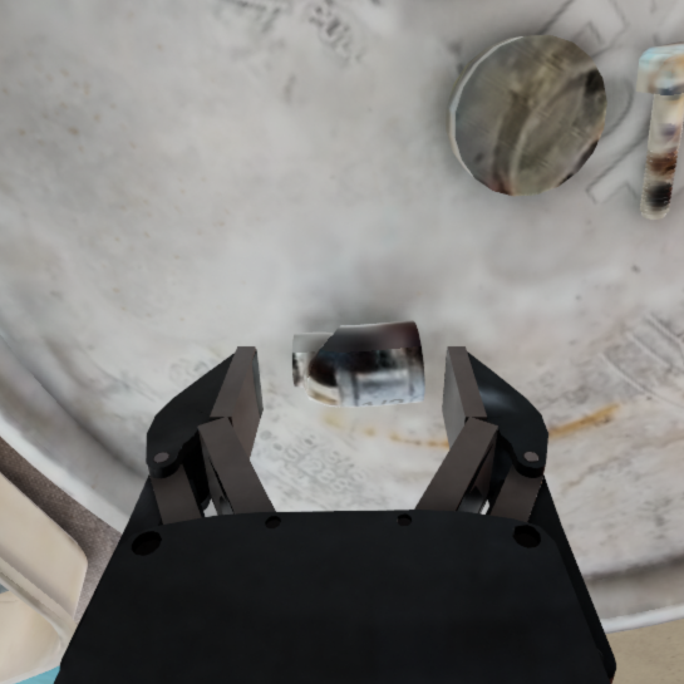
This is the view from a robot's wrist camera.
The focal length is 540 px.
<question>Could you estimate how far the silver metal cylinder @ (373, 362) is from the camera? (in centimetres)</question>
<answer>18.2 centimetres</answer>
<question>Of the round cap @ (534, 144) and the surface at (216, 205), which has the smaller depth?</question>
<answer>The round cap @ (534, 144)</answer>
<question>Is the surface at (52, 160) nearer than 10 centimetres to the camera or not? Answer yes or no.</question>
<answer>No</answer>
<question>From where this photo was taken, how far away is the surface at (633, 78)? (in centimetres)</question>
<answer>15.3 centimetres</answer>
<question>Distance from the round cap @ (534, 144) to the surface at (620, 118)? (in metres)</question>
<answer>0.037 metres</answer>
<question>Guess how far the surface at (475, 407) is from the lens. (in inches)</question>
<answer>5.9 inches</answer>
